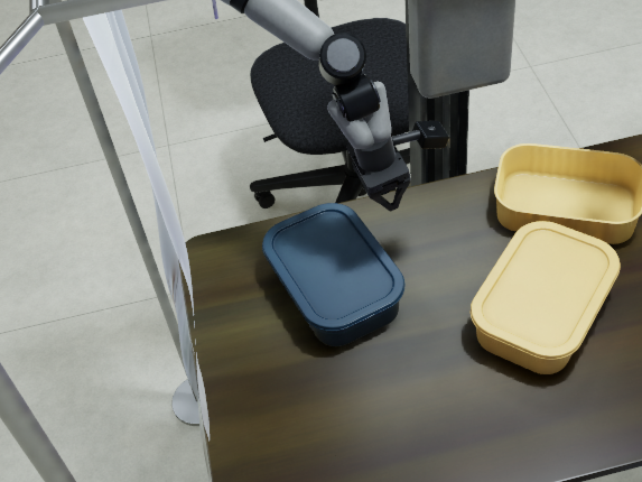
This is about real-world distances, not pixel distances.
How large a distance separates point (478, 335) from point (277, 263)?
1.115ft

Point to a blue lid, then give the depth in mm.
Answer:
(316, 250), 1504 mm

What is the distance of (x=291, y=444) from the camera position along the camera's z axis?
1351 millimetres

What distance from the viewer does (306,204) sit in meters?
2.69

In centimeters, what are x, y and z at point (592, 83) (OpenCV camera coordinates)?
(86.2, -50.0, 291.5)

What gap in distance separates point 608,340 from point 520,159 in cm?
38.2

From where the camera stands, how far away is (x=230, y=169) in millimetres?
2811

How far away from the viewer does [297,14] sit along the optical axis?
4.114ft

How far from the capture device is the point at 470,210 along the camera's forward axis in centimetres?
161.9

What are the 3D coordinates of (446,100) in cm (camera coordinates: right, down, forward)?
(24.5, -27.5, 179.4)

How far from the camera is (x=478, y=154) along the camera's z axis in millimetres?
2755

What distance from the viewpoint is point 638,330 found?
1423mm

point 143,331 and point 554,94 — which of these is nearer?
point 143,331

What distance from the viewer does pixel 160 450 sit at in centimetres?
220.3

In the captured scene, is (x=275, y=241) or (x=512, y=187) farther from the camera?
(x=512, y=187)

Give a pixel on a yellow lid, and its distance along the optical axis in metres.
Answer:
(554, 272), 1.429 metres

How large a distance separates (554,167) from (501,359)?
407mm

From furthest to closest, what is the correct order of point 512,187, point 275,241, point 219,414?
point 512,187, point 275,241, point 219,414

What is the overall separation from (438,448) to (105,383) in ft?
4.08
